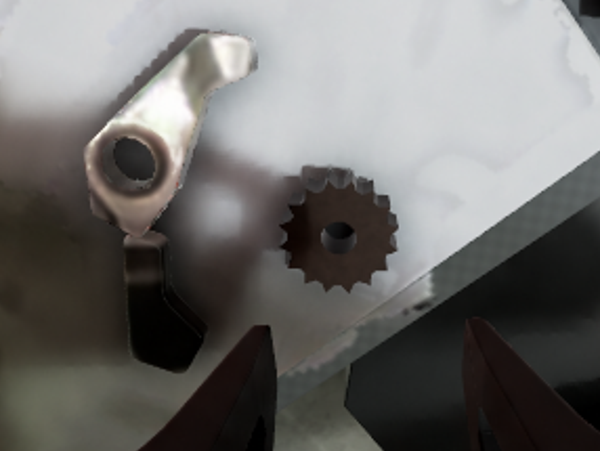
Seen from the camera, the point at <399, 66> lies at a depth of 15.7 cm.
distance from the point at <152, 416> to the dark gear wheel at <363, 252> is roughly 8.8 cm
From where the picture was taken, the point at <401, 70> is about 15.7 cm away.
